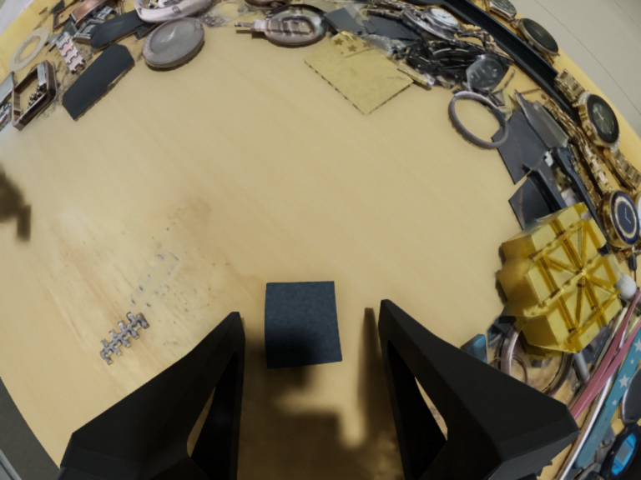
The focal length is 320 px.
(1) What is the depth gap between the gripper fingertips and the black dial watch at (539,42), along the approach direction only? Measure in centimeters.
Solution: around 11.1 centimeters
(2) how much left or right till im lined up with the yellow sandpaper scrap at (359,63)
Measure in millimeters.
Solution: right by 29 millimeters
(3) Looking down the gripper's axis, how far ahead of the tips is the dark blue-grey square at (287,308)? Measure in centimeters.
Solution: around 1.0 centimeters
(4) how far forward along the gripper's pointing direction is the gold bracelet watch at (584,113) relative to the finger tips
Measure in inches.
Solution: around 2.5 inches
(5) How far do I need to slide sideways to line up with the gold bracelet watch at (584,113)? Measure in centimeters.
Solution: right by 16.8 centimeters
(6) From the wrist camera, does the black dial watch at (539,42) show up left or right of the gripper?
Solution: right
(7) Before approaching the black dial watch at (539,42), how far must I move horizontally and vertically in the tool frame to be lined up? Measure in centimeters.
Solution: right by 16.1 centimeters, up by 12.2 centimeters
